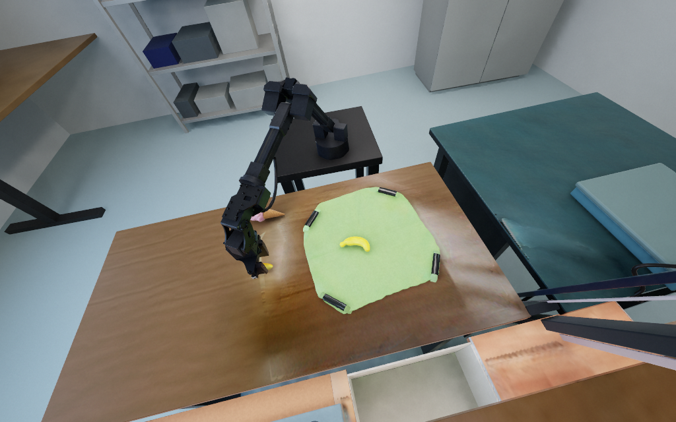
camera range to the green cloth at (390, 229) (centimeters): 62.6
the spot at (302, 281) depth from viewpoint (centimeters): 56.9
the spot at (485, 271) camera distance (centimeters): 54.3
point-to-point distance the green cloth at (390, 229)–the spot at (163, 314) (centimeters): 55.7
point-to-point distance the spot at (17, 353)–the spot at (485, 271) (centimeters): 214.9
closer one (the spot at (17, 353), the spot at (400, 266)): spot at (400, 266)
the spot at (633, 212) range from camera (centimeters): 54.3
